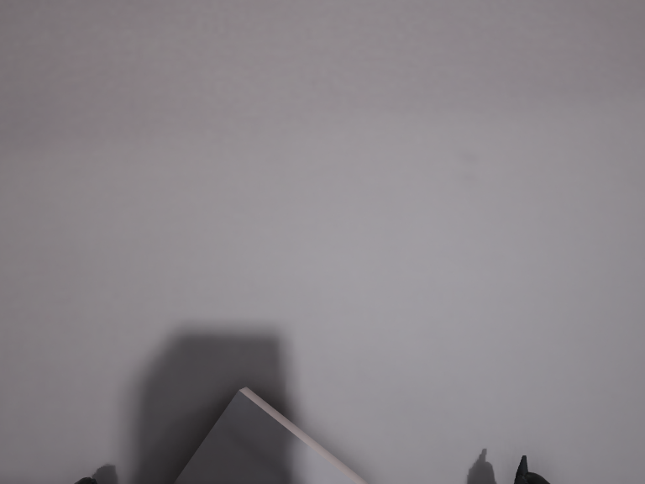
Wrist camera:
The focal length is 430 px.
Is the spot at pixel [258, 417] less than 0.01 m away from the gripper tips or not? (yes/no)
No
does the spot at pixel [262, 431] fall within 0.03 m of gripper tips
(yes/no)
Yes
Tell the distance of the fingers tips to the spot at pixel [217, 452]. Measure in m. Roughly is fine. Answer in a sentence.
Distance is 0.02 m.
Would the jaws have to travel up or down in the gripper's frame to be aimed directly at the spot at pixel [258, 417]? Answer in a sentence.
Go up.
